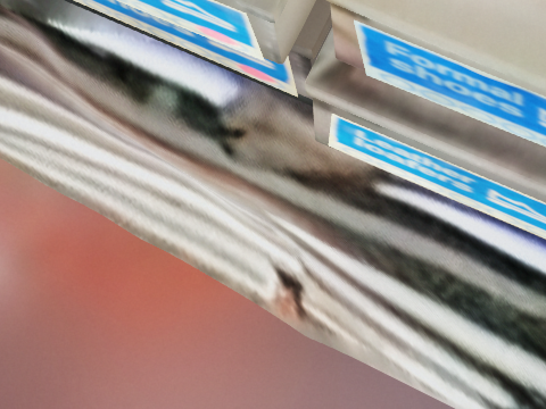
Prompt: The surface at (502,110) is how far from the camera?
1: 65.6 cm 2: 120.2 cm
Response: 1

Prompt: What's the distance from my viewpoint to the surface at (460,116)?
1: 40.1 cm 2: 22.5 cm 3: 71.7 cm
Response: 3

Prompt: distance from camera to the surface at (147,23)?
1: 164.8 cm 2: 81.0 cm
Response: 2

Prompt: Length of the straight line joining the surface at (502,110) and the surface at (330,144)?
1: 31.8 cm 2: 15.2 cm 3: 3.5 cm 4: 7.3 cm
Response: 2

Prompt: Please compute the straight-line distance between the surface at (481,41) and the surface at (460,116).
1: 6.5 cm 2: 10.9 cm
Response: 2

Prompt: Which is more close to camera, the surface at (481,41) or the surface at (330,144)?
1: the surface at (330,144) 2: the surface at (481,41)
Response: 2

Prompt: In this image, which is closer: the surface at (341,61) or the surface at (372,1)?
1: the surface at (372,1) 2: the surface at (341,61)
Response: 1

